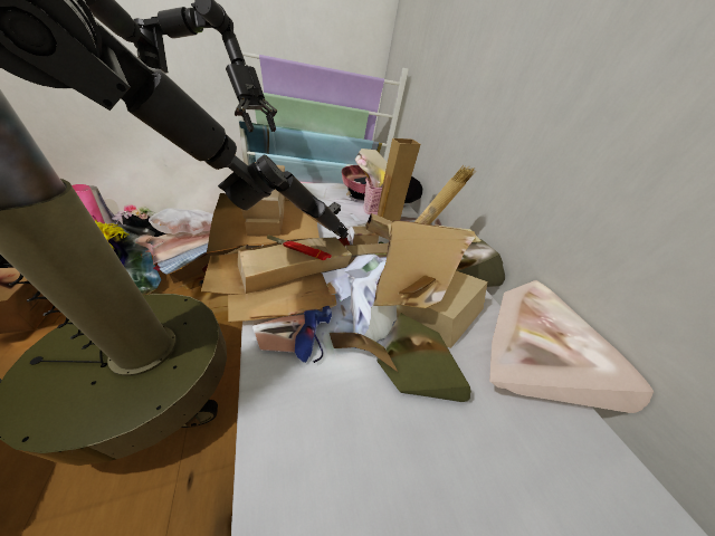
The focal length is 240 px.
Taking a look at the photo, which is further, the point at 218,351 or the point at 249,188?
the point at 218,351

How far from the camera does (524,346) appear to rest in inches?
20.16

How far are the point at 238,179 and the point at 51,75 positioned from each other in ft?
0.862

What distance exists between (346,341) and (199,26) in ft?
3.601

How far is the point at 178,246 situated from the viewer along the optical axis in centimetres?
145.0

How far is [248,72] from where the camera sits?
32.21 inches

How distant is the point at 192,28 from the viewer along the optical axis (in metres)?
0.778

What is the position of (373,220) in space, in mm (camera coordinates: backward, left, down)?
(-766, -52, -152)

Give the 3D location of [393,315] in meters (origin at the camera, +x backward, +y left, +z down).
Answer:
(-0.581, -0.089, 0.116)

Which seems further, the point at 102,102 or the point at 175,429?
the point at 175,429

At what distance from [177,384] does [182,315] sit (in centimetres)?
29.9

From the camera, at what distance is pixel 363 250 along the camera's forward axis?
73.1 centimetres

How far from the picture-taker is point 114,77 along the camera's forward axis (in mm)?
196

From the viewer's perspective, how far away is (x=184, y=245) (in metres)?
1.457

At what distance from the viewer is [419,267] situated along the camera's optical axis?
0.573 metres

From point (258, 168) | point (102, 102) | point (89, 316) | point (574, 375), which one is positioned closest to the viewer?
point (102, 102)

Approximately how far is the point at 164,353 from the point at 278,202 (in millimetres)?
698
